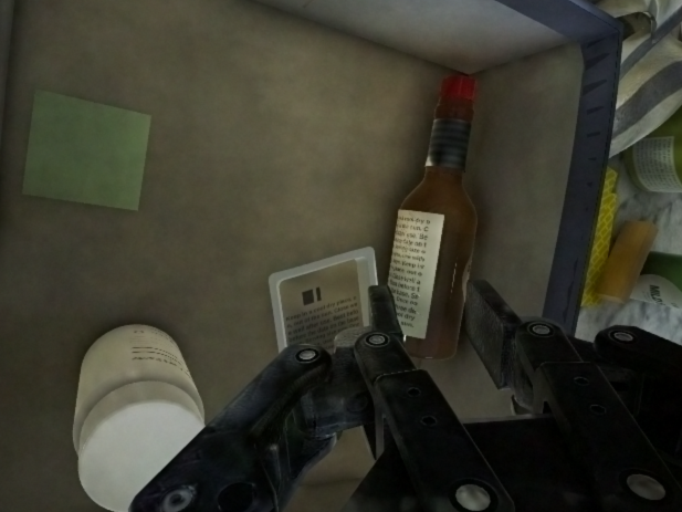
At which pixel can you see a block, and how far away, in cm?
(628, 273), 41.3 cm

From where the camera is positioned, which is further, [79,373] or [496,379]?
[79,373]

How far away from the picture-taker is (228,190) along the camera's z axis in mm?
275

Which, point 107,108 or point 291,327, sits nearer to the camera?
point 107,108

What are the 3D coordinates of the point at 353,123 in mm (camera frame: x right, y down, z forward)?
(8, -85, 303)

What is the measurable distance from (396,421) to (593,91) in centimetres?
23.7

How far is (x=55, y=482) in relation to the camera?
256 mm

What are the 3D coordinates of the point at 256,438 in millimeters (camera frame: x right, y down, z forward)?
(-16, 36, 93)

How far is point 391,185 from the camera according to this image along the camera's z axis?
12.69 inches

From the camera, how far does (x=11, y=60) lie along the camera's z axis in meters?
0.223

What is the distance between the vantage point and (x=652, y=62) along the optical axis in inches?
13.90

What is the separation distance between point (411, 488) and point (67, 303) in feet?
0.742

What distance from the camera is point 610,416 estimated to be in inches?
3.34

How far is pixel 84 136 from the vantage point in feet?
0.782

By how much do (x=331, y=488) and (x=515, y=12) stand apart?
1.022ft

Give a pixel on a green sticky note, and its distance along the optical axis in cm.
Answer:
[93, 169], 24.2 cm

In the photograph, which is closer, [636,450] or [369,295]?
[636,450]

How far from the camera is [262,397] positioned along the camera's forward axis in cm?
10.3

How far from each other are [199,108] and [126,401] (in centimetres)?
16.0

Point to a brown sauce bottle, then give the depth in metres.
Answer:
[425, 322], 0.291 metres
